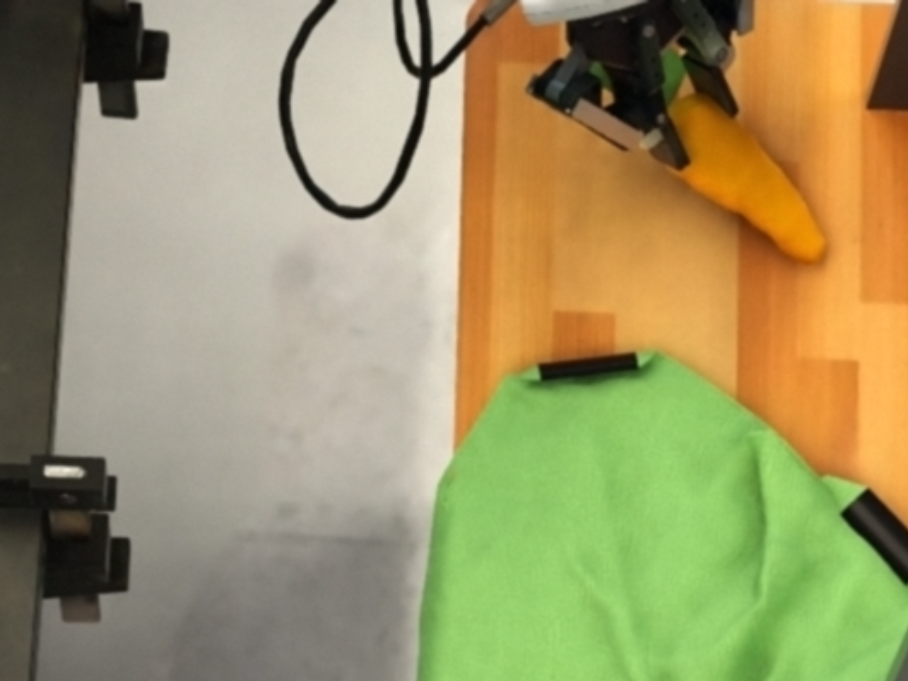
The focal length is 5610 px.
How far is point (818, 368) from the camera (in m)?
2.739
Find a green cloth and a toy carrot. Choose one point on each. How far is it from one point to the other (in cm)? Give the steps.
Green cloth: pixel (592, 657), depth ~ 266.9 cm
Toy carrot: pixel (754, 183), depth ~ 273.5 cm
Gap across the image ~ 24.2 cm
Depth gap = 273.5 - 266.9 = 6.6 cm
Total distance = sqrt(gap across the image**2 + depth gap**2) = sqrt(24.2**2 + 6.6**2) = 25.1 cm
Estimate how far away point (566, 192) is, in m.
2.762
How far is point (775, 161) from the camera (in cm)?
277.7
